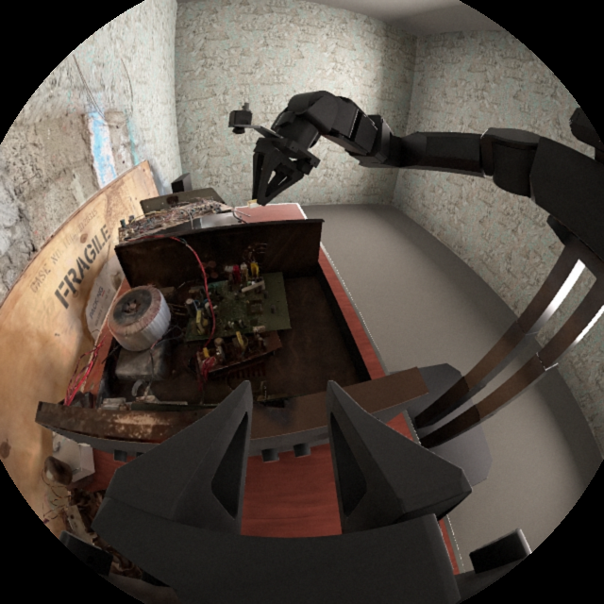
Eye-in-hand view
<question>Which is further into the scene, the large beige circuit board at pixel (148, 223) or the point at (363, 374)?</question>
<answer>the large beige circuit board at pixel (148, 223)</answer>
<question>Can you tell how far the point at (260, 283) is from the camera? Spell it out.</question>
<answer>sixteen inches</answer>
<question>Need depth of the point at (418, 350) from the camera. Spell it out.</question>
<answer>fifty-two inches</answer>
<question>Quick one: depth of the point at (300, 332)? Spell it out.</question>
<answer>fifteen inches</answer>
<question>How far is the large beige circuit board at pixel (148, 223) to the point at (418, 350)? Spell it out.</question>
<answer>fifty-eight inches</answer>
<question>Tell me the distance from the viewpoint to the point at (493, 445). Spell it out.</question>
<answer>thirty-two inches</answer>
